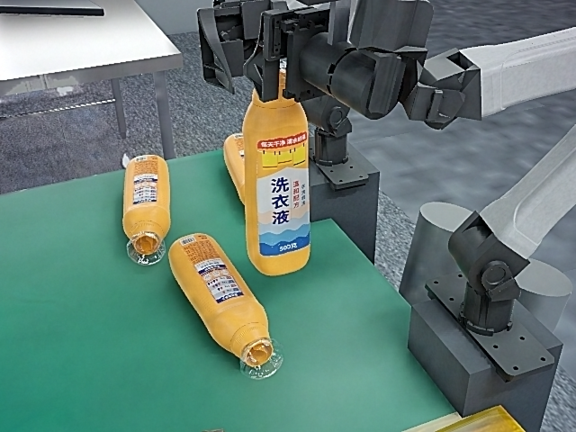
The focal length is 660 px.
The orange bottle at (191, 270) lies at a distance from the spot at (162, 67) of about 115 centimeters.
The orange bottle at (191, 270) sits 102 centimeters from the camera.
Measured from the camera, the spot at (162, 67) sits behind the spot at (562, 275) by 92 centimeters.
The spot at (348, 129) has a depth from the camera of 121 centimeters.
